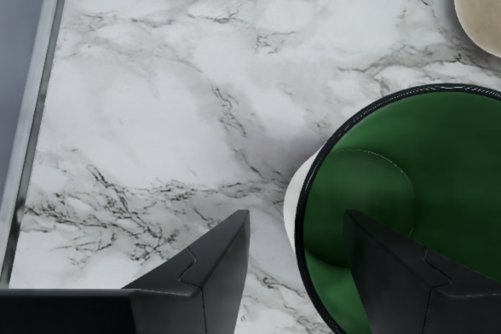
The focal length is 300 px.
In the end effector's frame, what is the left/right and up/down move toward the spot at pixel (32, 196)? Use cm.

You'd move 17.9 centimetres left and 3.6 centimetres down.

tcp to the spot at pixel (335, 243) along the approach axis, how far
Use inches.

3.3 inches along the approach axis.

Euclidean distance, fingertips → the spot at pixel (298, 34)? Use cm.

The spot at pixel (298, 34) is 15.8 centimetres away.

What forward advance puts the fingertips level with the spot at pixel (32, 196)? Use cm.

The spot at pixel (32, 196): 9.5 centimetres.

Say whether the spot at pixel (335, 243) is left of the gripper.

Nope

